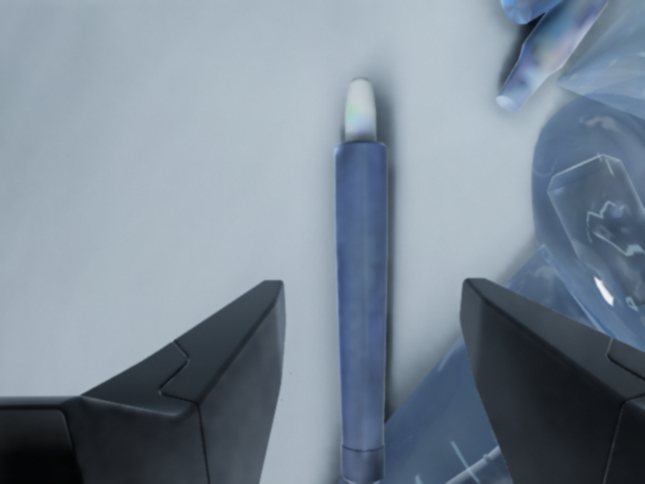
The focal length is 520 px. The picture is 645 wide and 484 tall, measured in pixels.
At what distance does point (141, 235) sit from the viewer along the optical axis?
0.550 ft

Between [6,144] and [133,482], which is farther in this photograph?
[6,144]

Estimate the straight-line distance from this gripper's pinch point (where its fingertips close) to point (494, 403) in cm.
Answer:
3.1

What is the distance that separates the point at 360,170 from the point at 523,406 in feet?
0.302

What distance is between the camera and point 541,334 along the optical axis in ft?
0.246

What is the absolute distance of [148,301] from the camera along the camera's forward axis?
16.7 cm

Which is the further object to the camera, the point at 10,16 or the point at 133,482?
the point at 10,16

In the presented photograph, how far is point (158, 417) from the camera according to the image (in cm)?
4.8

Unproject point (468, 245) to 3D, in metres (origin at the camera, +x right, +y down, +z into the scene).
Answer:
(0.049, 0.001, 0.174)

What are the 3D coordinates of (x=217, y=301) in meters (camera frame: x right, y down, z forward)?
(-0.034, 0.019, 0.168)

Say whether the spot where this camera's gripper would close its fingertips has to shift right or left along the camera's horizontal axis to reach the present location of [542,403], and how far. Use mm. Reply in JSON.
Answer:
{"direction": "right", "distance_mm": 21}

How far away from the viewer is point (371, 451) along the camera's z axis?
0.156 m

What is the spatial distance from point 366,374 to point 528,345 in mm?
85

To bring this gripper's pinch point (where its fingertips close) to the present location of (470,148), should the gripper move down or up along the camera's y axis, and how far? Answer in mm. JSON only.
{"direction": "up", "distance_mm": 44}

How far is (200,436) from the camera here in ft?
0.192

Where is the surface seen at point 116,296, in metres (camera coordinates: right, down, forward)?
(-0.066, 0.017, 0.166)

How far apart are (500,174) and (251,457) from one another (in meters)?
0.131

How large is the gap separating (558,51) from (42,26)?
16.5cm

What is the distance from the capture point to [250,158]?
171 millimetres

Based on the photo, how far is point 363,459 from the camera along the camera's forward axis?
0.156 meters

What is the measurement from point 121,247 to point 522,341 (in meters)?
0.130

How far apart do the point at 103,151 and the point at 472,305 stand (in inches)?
5.02

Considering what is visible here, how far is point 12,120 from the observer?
6.57 inches

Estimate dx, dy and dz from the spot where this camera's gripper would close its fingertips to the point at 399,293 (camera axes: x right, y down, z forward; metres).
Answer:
(0.015, 0.004, 0.063)
